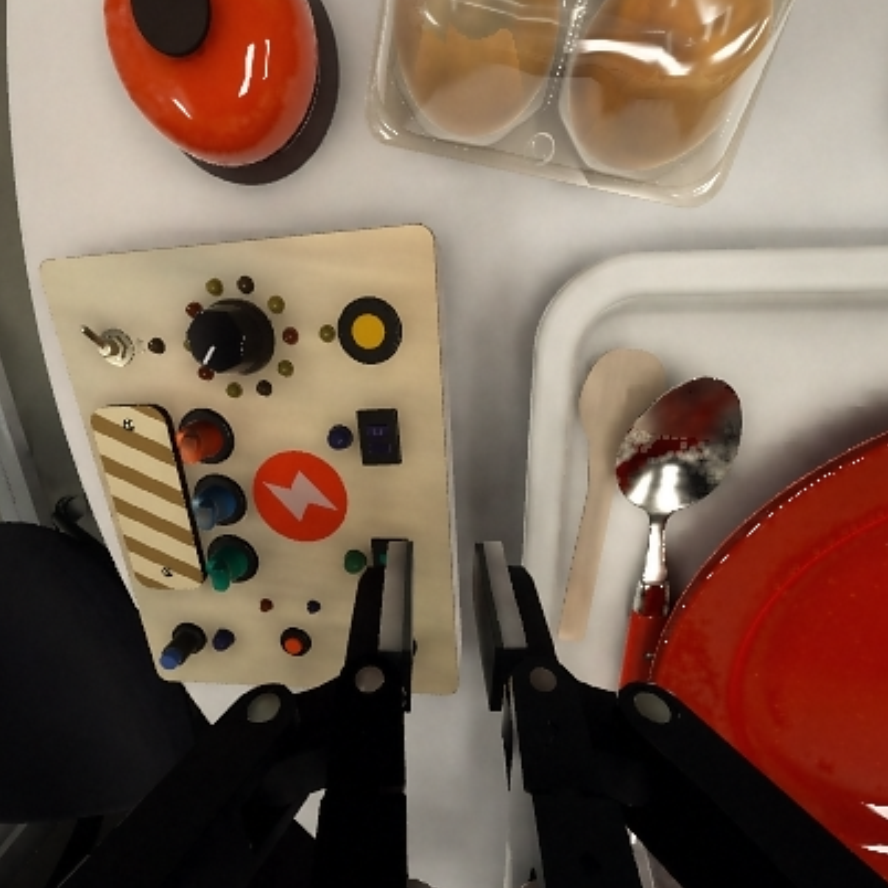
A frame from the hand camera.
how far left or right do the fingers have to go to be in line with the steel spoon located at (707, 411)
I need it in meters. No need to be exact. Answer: 0.09 meters right to line up with the steel spoon located at (707, 411).
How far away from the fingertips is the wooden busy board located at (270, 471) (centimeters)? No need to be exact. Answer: I'd put it at 9 centimeters.
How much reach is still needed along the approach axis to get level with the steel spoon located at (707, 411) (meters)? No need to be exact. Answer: Looks like 0.05 meters.
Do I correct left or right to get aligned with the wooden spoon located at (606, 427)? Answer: Right for the wooden spoon located at (606, 427).
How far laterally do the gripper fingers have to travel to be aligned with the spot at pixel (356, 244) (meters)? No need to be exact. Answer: About 0.03 meters left, I think.
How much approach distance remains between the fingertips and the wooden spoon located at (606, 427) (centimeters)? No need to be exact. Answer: It's 7 centimeters.
